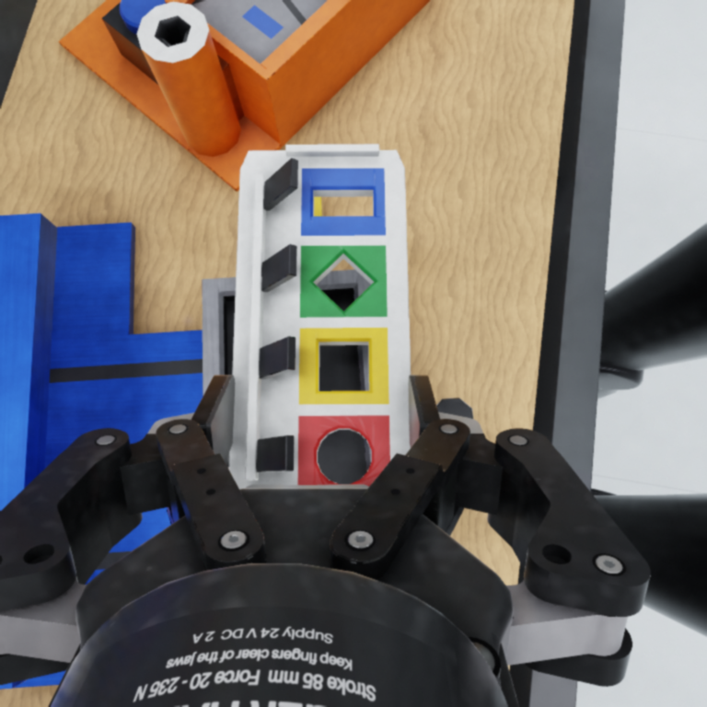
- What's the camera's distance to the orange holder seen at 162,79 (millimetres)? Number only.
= 298
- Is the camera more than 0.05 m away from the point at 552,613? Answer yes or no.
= yes
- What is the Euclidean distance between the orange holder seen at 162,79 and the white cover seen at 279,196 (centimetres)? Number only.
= 14.0
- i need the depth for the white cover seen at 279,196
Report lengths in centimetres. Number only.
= 21.0
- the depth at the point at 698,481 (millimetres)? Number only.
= 1186
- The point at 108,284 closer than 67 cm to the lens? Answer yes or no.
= yes
